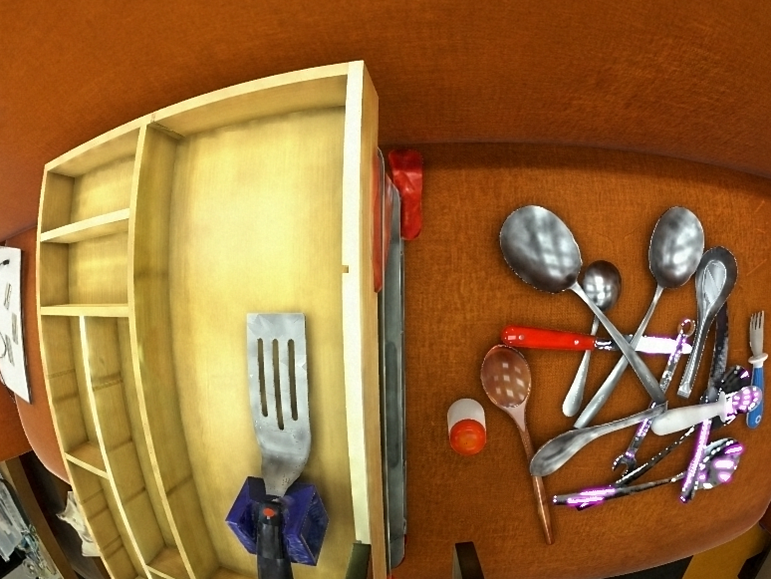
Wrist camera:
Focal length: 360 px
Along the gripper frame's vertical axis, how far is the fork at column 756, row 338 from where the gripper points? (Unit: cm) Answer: up 6.8 centimetres
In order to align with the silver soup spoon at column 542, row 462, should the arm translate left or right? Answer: right
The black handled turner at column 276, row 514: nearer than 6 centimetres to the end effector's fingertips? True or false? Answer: false
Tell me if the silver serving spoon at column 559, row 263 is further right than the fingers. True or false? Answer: true
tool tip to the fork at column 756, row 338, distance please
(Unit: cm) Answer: 41.3 centimetres
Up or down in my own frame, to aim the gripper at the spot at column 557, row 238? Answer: up
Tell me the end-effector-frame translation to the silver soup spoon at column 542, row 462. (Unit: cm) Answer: right 12.4 centimetres; down 4.5 centimetres; forward 18.8 centimetres
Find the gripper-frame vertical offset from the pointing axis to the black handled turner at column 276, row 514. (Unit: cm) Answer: down 2.0 centimetres
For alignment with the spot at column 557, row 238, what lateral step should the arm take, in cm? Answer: right 12.6 centimetres
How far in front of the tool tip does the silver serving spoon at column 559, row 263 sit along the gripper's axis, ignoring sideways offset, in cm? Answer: 17.7 centimetres
